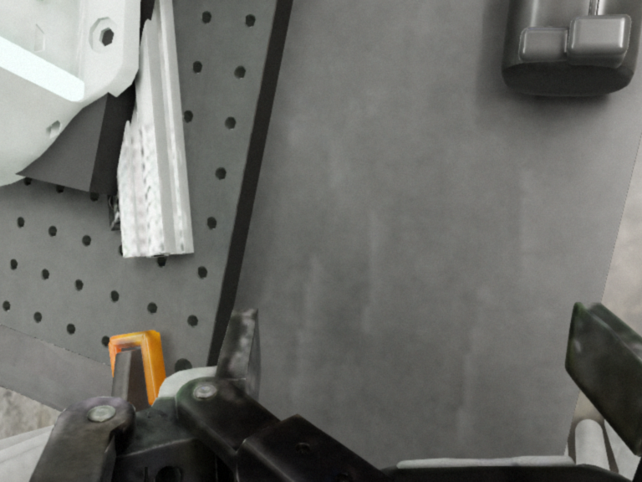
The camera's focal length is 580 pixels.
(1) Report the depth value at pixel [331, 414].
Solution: Approx. 27.9 centimeters.
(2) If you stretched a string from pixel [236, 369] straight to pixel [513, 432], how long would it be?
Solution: Approx. 17.1 centimeters.
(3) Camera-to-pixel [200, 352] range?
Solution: Approx. 28.8 centimeters.
